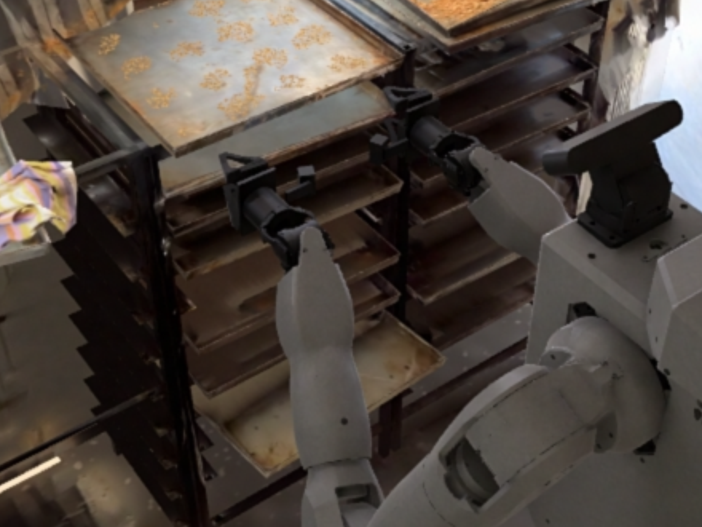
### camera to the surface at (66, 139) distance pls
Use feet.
~6.8 feet

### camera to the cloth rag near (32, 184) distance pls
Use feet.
~5.6 feet

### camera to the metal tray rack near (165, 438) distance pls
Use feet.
~7.7 feet

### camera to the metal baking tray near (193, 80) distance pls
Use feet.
~6.5 feet

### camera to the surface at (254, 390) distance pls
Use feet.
~7.6 feet

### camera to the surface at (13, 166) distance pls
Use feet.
~5.7 feet

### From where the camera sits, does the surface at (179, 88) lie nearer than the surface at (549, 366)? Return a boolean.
false

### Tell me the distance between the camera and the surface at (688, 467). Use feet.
~4.1 feet

